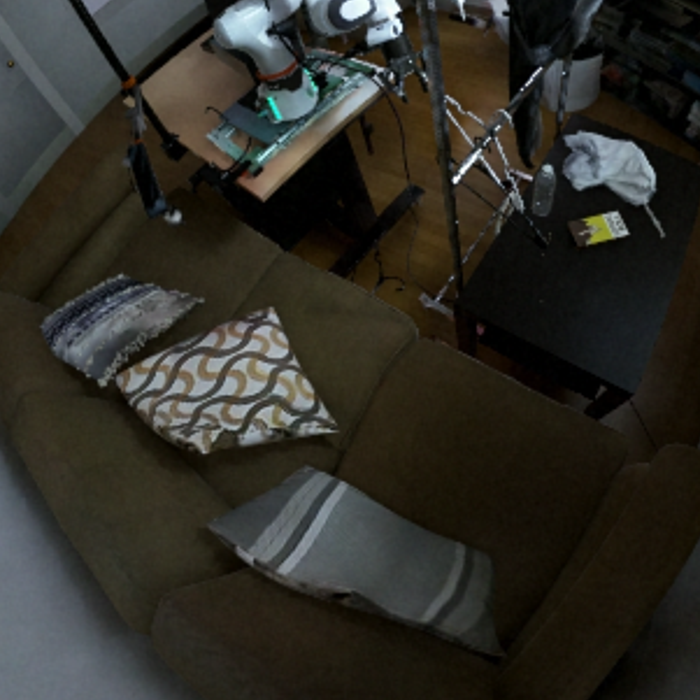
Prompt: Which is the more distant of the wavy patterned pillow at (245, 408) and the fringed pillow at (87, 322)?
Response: The fringed pillow.

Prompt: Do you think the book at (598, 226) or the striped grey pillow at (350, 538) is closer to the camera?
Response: The striped grey pillow.

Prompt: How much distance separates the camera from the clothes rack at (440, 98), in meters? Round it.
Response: Roughly 0.60 meters.

